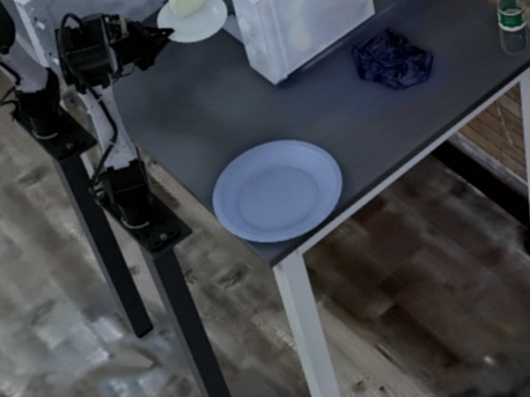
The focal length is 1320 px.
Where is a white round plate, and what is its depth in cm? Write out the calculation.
Pixel: (200, 30)
Endpoints: (163, 27), (226, 8)
Apparent size = √((226 - 163)² + (27 - 8)²) = 66 px
Actual size ≈ 14.6 cm
Depth = focal length × actual size / apparent size = 1320 × 14.6 / 66 = 292.0 cm
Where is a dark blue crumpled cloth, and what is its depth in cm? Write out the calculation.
Pixel: (395, 53)
Endpoints: (359, 77), (419, 47)
Apparent size = √((419 - 359)² + (77 - 47)²) = 67 px
Actual size ≈ 15.5 cm
Depth = focal length × actual size / apparent size = 1320 × 15.5 / 67 = 305.4 cm
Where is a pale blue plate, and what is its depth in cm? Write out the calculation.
Pixel: (280, 190)
Endpoints: (215, 211), (340, 170)
Apparent size = √((340 - 215)² + (211 - 170)²) = 132 px
Actual size ≈ 26.7 cm
Depth = focal length × actual size / apparent size = 1320 × 26.7 / 132 = 267.0 cm
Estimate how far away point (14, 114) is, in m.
2.952
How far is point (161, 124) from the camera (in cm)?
292.7
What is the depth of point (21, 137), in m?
4.016
